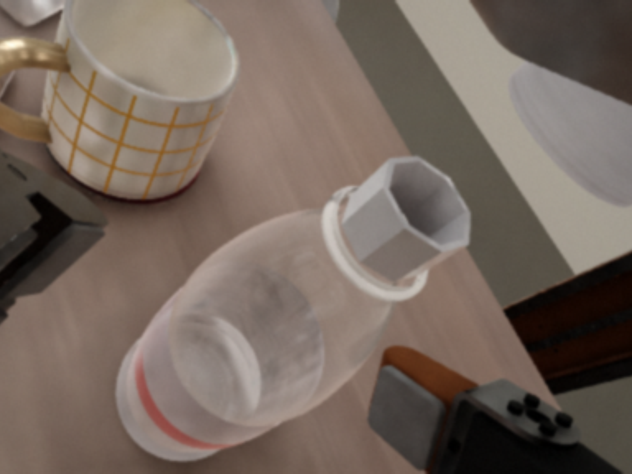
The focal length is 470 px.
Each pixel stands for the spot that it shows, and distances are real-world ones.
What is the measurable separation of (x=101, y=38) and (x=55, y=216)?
0.18m

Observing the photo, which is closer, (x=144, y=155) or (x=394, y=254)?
(x=394, y=254)

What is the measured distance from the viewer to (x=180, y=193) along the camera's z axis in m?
0.27

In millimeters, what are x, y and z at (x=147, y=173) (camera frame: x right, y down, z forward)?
(-86, -32, 233)

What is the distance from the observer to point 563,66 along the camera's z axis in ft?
0.11

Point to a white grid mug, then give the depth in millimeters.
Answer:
(153, 139), 215 millimeters

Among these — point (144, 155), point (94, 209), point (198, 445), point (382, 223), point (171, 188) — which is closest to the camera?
point (382, 223)

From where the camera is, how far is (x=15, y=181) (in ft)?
0.32

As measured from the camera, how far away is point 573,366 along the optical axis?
2.382ft

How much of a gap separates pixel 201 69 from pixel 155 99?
3.11 inches

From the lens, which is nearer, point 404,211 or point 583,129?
point 583,129

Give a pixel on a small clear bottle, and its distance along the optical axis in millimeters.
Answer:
[178,389], 144 millimeters

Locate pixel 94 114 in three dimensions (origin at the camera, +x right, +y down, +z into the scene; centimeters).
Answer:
(-9.9, -5.5, 20.4)

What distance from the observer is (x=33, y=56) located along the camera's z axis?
18.4cm

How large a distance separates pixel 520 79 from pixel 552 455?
0.09 metres

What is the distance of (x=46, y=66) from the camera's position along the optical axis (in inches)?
7.44

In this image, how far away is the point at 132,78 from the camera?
28.3 cm

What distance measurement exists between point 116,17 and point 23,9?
2.92 inches

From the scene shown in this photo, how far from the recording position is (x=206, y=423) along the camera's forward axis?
0.15 metres
